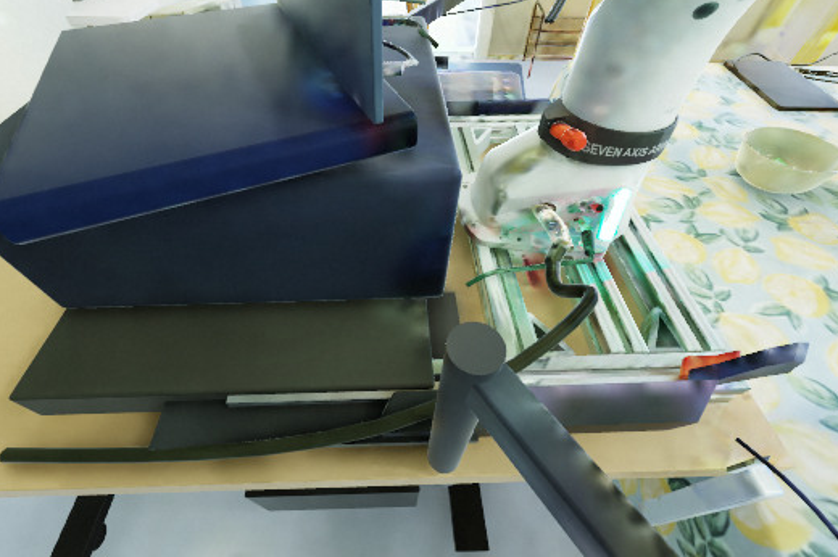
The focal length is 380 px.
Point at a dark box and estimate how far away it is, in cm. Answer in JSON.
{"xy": [189, 92], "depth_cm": 29.9}
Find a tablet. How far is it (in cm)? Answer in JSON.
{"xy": [774, 78], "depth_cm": 93.4}
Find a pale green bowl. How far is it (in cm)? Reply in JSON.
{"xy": [806, 153], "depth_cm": 68.0}
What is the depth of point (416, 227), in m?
0.320
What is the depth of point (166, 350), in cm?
37.0
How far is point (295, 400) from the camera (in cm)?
34.3
